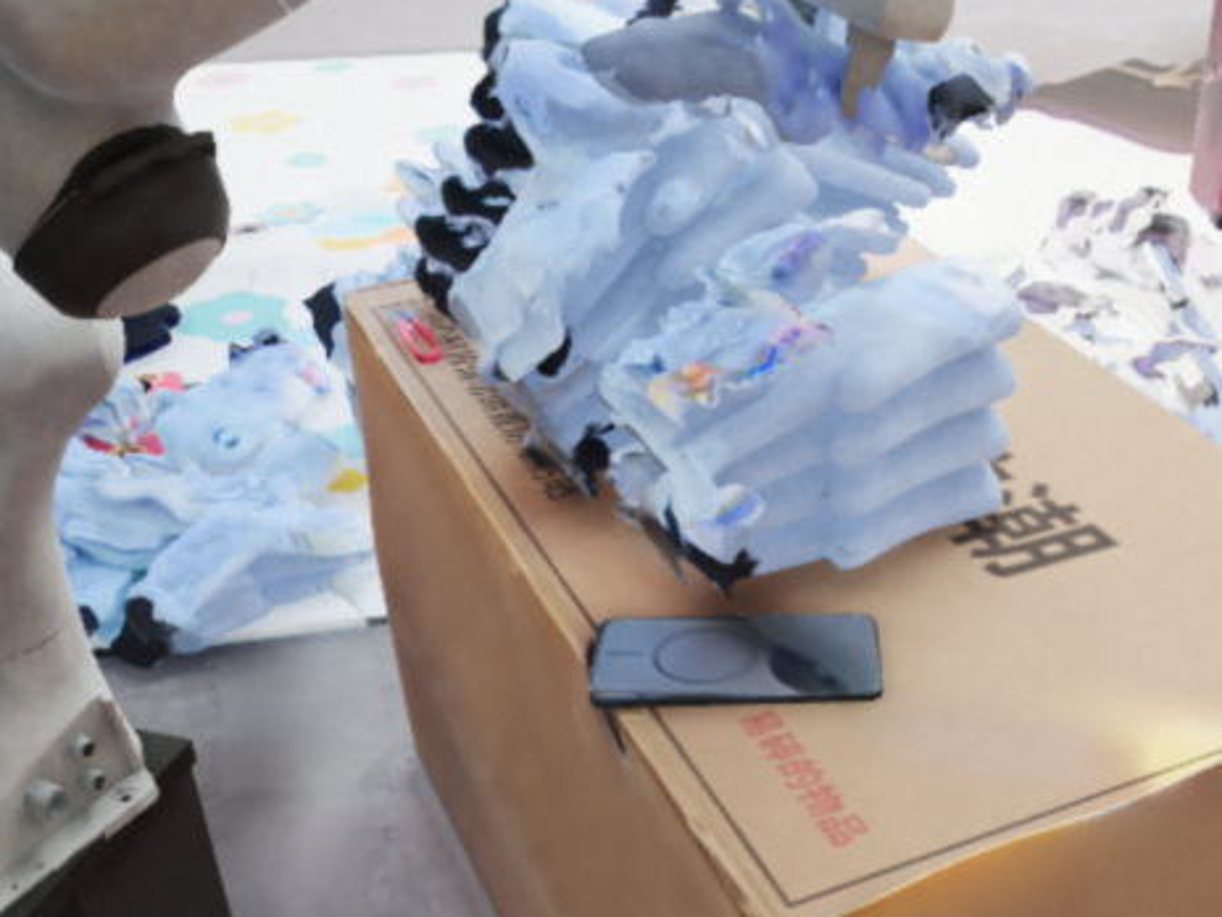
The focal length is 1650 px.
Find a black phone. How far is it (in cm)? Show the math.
Pixel: (757, 662)
Edge pixels: (592, 664), (882, 654)
Size in the image = √((882 − 592)² + (664 − 654)²) = 290 px
Actual size ≈ 15.4 cm
Distance = focal length × actual size / size in the image = 1650 × 15.4 / 290 = 87.6 cm
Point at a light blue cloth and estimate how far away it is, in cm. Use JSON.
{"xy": [264, 367], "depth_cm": 207.1}
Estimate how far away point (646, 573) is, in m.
0.967
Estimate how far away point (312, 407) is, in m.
2.117
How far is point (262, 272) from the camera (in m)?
2.466
